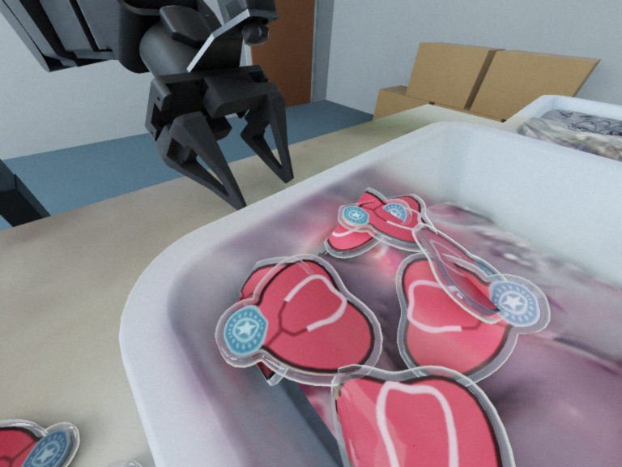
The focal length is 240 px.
Query: How much distance separates the camera from the loose red heart located at 317,338, in m? No need to be exact.
Result: Approximately 0.09 m
Query: depth of pixel 104,190
(Unit: m) No need to be exact.
Result: Approximately 1.55 m
Query: Distance from camera: which is greater, pixel 348,353 or pixel 336,186?
Result: Pixel 336,186
Query: Straight-line distance, the loose red heart located at 317,338 to pixel 336,186, in m? No need to be exact.
Result: Approximately 0.09 m
